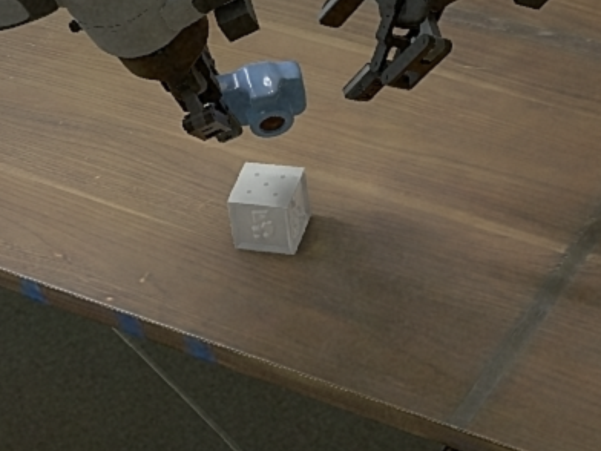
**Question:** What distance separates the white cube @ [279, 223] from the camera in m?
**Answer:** about 1.90 m

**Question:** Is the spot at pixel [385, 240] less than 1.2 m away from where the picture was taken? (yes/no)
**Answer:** no

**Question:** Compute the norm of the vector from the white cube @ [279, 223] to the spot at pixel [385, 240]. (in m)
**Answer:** about 0.09 m

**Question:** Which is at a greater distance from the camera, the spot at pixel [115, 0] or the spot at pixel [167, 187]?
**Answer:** the spot at pixel [167, 187]

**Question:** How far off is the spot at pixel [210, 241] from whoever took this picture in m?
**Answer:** about 1.94 m

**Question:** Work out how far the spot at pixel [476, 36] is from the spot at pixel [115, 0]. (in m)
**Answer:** about 0.57 m

